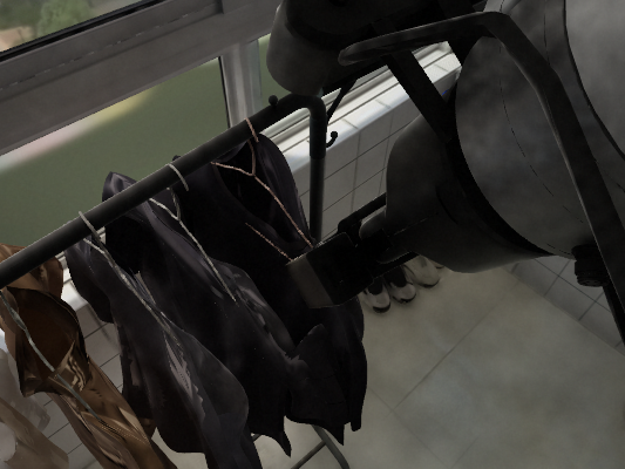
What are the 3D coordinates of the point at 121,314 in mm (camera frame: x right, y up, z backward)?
(-287, -121, -769)

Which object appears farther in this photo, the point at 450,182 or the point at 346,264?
the point at 346,264

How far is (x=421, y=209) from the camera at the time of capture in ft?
0.641

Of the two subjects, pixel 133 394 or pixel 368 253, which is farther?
pixel 133 394

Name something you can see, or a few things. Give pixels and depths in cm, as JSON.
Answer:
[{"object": "garment rack", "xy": [75, 232], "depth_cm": 52.9}]

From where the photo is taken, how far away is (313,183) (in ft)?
2.602

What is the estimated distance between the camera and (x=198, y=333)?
96.0cm

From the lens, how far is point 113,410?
58.2 cm

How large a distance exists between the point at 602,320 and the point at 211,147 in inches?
71.23

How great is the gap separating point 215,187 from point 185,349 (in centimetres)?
26.4

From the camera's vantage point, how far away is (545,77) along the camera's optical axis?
3.79 inches

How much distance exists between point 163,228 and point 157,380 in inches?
11.69

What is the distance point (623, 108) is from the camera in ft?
0.359

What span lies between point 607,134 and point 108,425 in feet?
1.849

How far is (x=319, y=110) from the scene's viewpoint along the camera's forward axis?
0.678m

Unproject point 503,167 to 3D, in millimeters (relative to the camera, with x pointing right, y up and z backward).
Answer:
(54, 19, -144)

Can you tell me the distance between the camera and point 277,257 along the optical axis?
2.726ft
